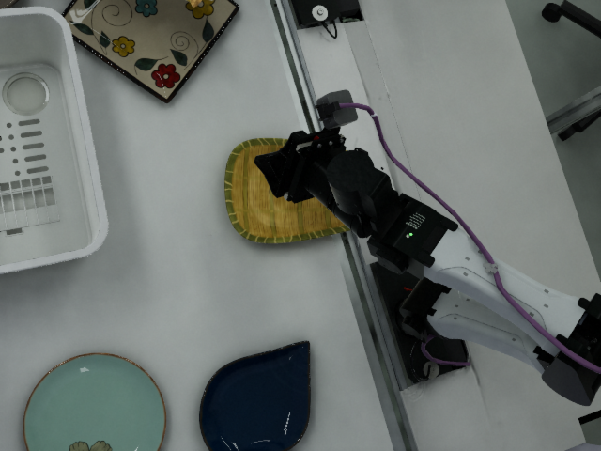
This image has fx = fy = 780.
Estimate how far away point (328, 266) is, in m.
1.268
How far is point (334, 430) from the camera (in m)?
1.225
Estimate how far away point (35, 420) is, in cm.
111.7
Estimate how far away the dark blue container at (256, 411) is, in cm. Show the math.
Actual size ≈ 16.4 cm
Edge pixels: (202, 395), (310, 395)
Apparent size = 310 - 202 = 108 px
Depth = focal length * actual size / apparent size = 780 * 16.4 / 108 = 118.4 cm
